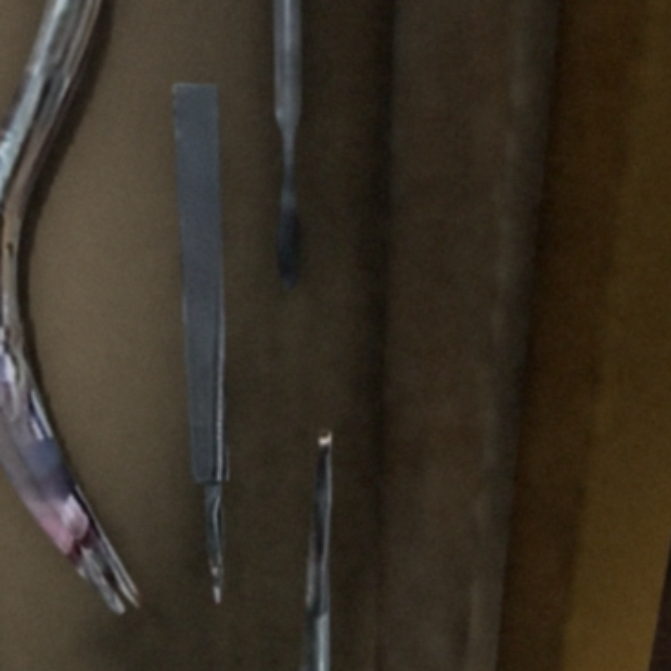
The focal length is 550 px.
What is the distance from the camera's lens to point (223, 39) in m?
0.116

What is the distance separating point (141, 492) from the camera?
14.2 centimetres

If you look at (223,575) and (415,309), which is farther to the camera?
(223,575)

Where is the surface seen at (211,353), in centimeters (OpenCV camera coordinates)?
(-3.0, 0.4, 13.3)

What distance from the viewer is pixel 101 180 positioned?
0.120 meters

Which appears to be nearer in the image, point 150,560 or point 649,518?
point 649,518

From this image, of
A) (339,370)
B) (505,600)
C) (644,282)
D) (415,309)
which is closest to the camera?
(644,282)

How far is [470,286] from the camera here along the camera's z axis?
0.284 ft

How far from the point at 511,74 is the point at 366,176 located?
0.061 meters

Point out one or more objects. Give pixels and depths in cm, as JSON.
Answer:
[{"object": "scalpel", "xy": [203, 384], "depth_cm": 13.4}]

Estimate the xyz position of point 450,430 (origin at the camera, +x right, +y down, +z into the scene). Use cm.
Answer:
(2.0, 1.6, 9.8)

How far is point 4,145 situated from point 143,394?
0.063 meters

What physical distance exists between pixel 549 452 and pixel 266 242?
7.9 centimetres

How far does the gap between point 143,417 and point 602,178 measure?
0.114 m

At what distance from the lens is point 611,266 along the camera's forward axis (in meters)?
0.063

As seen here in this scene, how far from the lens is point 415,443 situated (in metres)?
0.119

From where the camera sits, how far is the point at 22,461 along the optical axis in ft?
0.413

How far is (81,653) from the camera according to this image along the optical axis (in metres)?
0.153
